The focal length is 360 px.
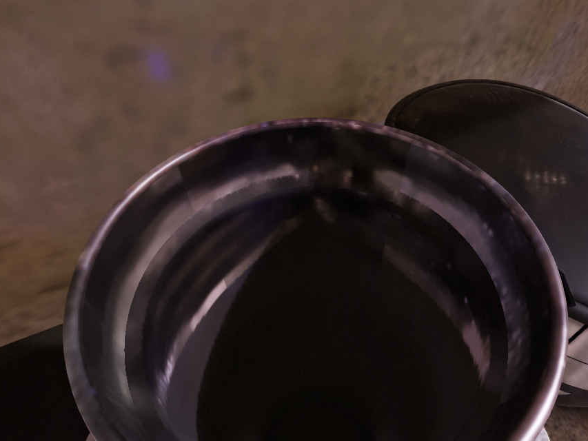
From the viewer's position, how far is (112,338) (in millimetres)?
65

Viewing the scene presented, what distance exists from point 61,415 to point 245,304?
0.582ft

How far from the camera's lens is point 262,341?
0.482 ft

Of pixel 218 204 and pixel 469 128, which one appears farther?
pixel 469 128

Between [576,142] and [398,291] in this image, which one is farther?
[576,142]

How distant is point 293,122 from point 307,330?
0.099 meters

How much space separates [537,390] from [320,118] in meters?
0.069

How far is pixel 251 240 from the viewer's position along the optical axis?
0.107 m

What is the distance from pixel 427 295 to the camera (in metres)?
0.099

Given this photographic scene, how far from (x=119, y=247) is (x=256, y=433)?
150 millimetres

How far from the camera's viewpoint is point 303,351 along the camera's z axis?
16.9 centimetres

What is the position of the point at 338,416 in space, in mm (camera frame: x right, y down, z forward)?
(25, 111, 202)

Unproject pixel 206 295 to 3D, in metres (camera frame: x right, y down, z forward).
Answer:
(-0.025, 0.021, 0.103)

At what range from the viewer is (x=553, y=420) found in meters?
0.390

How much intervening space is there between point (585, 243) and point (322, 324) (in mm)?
132

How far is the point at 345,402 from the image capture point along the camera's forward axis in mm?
205

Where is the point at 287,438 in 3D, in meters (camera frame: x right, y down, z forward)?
(-0.003, 0.119, 0.197)

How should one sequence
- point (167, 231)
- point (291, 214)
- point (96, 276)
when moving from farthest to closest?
point (291, 214)
point (167, 231)
point (96, 276)

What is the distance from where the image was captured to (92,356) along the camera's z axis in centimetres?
5.5

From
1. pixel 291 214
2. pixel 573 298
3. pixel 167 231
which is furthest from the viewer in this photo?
pixel 573 298

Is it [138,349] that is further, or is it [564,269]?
[564,269]

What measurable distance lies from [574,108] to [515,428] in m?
0.282

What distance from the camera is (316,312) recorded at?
0.146m
